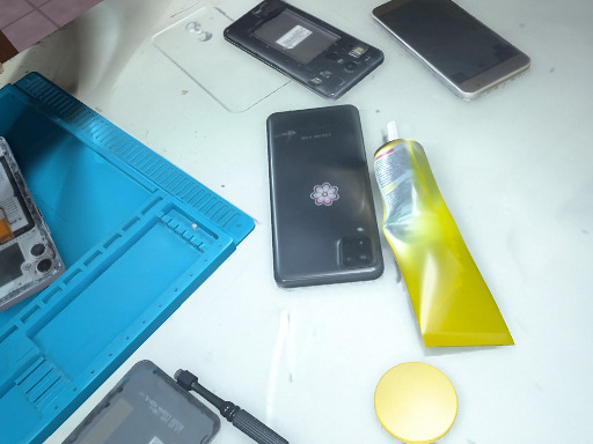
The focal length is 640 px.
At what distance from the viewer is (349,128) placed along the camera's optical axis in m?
0.511

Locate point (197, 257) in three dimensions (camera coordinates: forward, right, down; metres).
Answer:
(0.468, -0.072, 0.026)

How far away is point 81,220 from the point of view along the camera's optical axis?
1.644ft

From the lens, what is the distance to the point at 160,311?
0.435m

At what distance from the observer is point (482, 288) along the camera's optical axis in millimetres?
417

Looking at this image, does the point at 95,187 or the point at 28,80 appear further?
the point at 28,80

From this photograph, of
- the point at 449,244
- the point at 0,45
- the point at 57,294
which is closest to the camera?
the point at 449,244

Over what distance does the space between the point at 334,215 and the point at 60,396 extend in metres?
0.219

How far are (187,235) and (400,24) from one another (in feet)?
0.904

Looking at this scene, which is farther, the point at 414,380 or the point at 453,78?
the point at 453,78

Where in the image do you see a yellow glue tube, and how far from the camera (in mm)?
(444, 258), 421 mm

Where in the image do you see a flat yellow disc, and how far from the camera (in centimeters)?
(417,396), 38.8 centimeters

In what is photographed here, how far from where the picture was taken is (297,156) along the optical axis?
50.1cm

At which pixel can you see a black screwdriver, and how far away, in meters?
(270, 435), 0.380 meters

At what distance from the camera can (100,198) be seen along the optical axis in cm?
51.1

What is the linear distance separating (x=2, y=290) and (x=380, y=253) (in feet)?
0.888

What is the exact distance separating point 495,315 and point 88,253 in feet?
0.953

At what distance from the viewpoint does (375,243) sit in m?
0.448

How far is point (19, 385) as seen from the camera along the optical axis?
426 millimetres

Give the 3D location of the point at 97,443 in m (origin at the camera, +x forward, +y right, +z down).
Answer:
(0.400, -0.123, 0.138)

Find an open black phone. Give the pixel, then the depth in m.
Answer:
[322, 43], 0.582 m
